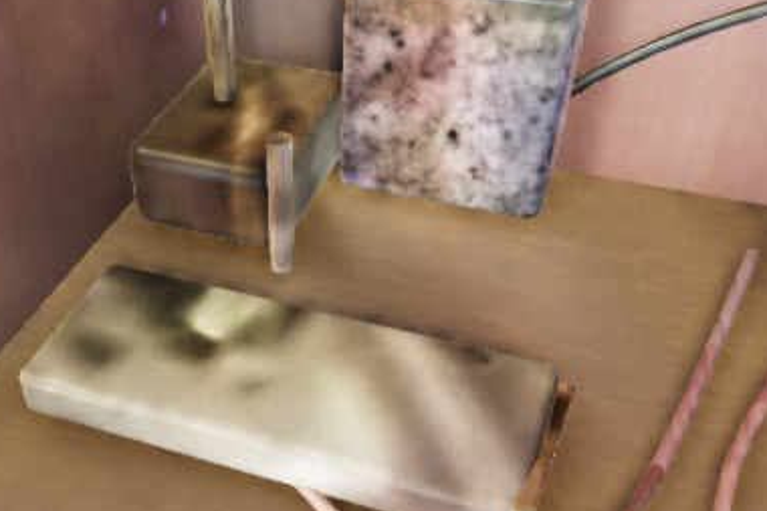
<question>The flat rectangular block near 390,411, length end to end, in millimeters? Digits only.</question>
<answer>130</answer>
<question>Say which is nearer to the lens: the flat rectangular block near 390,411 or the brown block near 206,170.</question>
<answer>flat rectangular block</answer>
